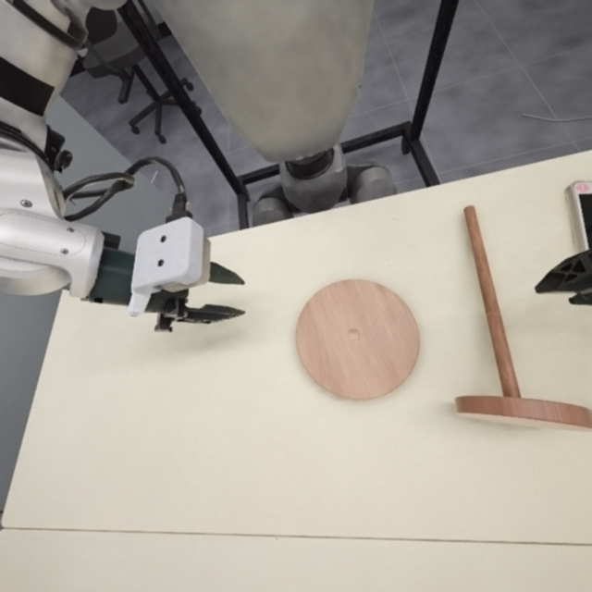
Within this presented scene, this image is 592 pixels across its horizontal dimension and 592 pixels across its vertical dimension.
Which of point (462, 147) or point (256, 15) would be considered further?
point (462, 147)

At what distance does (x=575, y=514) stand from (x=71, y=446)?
589mm

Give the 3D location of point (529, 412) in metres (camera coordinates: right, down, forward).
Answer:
(0.169, 0.084, 0.167)

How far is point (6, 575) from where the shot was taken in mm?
299

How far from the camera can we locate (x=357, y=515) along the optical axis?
0.24 meters

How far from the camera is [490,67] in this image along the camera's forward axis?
4.428 feet

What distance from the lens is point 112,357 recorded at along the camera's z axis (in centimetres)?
36.7

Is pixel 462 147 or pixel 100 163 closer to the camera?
pixel 100 163

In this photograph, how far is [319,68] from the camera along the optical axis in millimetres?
249

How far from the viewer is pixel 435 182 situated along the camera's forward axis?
1043 mm

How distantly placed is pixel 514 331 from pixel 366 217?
22.5 cm

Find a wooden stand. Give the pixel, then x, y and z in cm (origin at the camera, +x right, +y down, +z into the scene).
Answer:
[580,415], at (19.8, 8.3, 16.1)

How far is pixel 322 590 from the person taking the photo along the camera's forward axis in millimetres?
227

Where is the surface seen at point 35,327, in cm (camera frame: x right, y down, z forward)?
(-52.3, 6.4, 46.4)

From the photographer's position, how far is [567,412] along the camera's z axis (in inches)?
6.36

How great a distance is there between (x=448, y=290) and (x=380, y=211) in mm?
145

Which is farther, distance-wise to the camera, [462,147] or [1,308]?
[462,147]

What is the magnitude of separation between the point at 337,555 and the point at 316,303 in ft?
0.85
